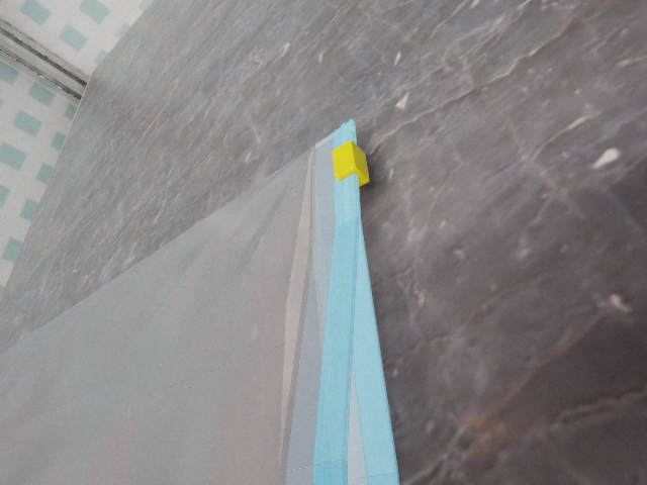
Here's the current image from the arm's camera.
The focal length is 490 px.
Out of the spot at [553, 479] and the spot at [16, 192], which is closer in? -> The spot at [553, 479].
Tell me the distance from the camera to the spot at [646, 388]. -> 87mm.
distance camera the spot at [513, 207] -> 122mm.
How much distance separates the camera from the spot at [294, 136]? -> 212mm.
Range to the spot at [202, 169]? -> 265mm.
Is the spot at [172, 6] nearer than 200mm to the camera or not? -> No.
